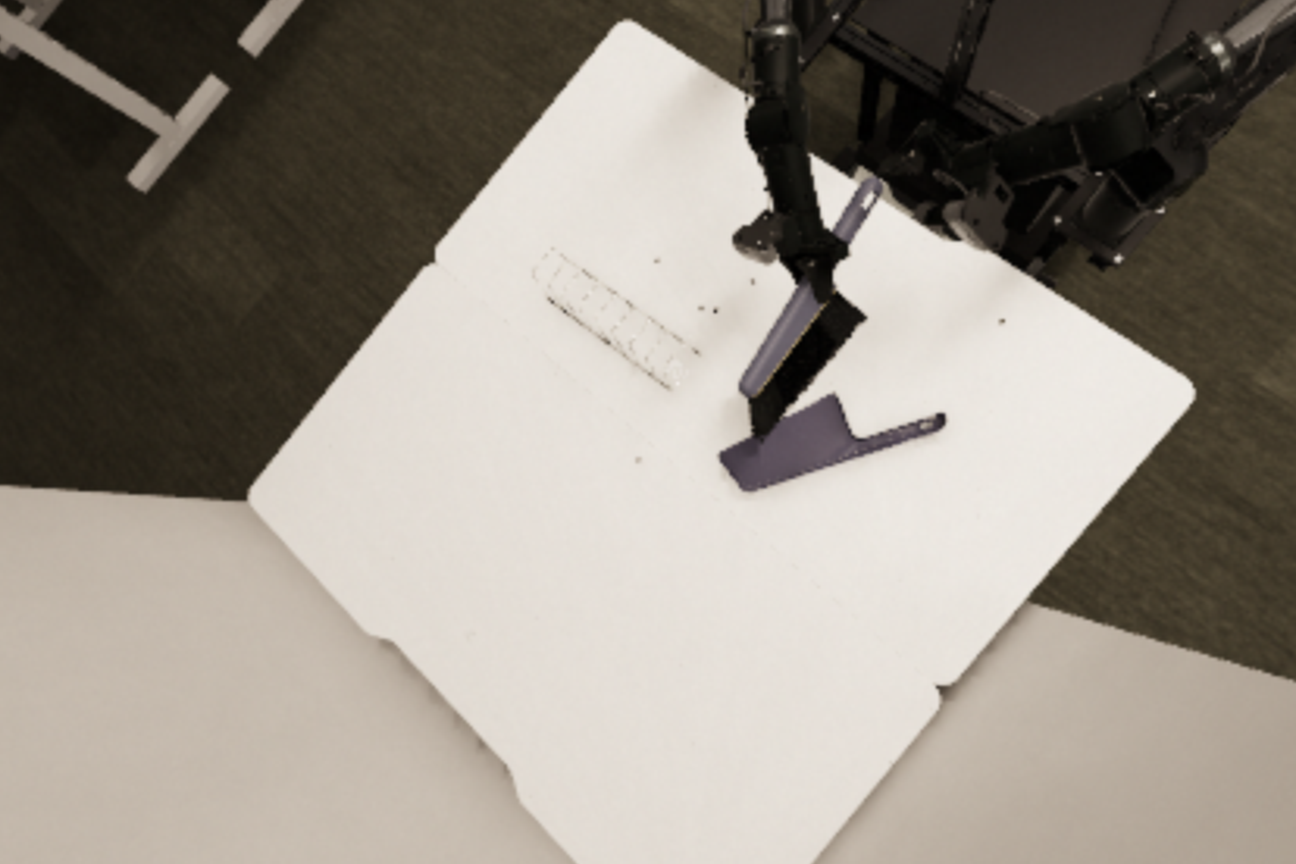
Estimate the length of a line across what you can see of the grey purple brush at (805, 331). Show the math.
Actual span ~ 19.9 cm
Edges: (748, 401), (838, 293)
Apparent span = sqrt((838 - 748)**2 + (401 - 293)**2) = 141 px
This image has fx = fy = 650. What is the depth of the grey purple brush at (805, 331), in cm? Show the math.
Distance = focal length * actual span / apparent span = 650 * 19.9 / 141 = 91.7 cm
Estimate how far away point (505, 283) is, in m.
1.223
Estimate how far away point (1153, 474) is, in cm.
163.3
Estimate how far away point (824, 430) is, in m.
1.067
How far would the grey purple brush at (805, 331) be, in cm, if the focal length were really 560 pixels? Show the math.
Distance = focal length * actual span / apparent span = 560 * 19.9 / 141 = 79.0 cm
